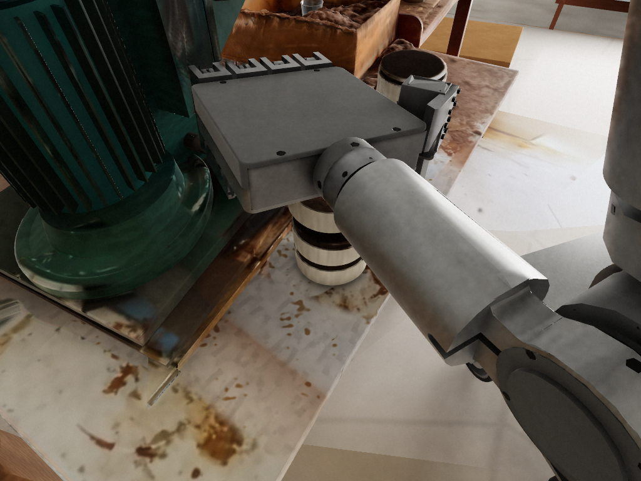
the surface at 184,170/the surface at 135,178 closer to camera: surface at 135,178
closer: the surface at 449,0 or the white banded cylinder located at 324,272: white banded cylinder located at 324,272
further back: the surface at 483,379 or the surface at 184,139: surface at 483,379
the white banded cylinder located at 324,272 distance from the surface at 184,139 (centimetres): 26.6
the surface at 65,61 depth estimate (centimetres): 31.4
